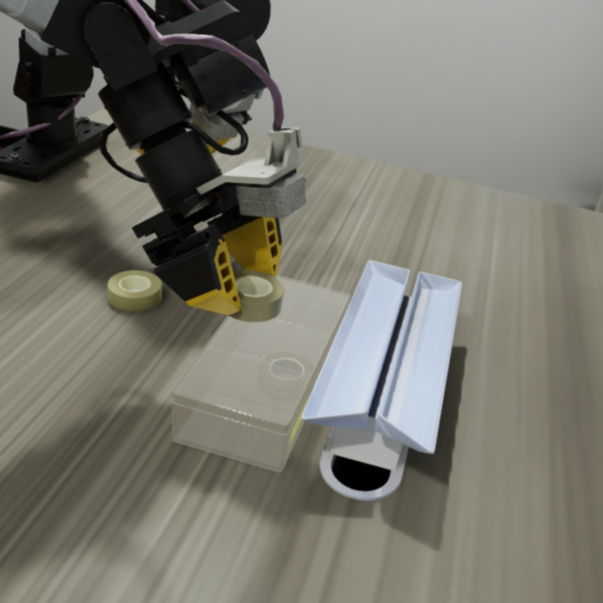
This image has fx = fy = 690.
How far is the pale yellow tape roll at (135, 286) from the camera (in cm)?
69.0
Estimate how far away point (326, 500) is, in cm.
55.6
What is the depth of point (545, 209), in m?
1.138
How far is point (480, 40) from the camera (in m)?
2.186
